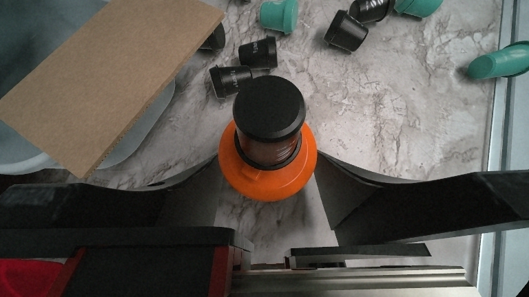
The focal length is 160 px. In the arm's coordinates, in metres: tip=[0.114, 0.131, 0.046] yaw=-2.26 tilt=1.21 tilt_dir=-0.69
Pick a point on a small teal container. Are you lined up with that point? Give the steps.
Small teal container: pixel (505, 67)
Where the gripper would land if lowered vertically: (267, 154)
Gap right in the picture ≈ 0.254 m
Gap up in the picture ≈ 0.080 m
Picture right, in the arm's axes = (cos(yaw), sin(yaw)) = (cos(-2.26), sin(-2.26)) = (-0.636, -0.772)
Picture up, in the arm's axes = (-sin(yaw), cos(yaw)) = (0.772, -0.636)
Move = gap right × picture right + gap up × picture up = 0.254 × (-0.636, -0.772) + 0.080 × (0.772, -0.636) = (-0.100, -0.247) m
Goal = tip + move = (0.114, 0.131) + (-0.100, -0.247) = (0.014, -0.116) m
Length of the move = √((-0.100)² + (-0.247)²) = 0.266 m
Lined up (within 0.02 m)? 0.266 ≥ 0.02, so no
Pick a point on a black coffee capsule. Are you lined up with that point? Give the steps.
Black coffee capsule: pixel (257, 60)
Where the gripper would land if lowered vertically: (267, 154)
Gap right in the picture ≈ -0.007 m
Gap up in the picture ≈ 0.103 m
Picture right, in the arm's axes = (cos(yaw), sin(yaw)) = (cos(-2.26), sin(-2.26)) = (-0.636, -0.772)
Picture up, in the arm's axes = (-sin(yaw), cos(yaw)) = (0.772, -0.636)
Move = gap right × picture right + gap up × picture up = -0.007 × (-0.636, -0.772) + 0.103 × (0.772, -0.636) = (0.084, -0.060) m
Goal = tip + move = (0.114, 0.131) + (0.084, -0.060) = (0.198, 0.071) m
Length of the move = √(0.084² + (-0.060)²) = 0.103 m
Lined up (within 0.02 m)? 0.103 ≥ 0.02, so no
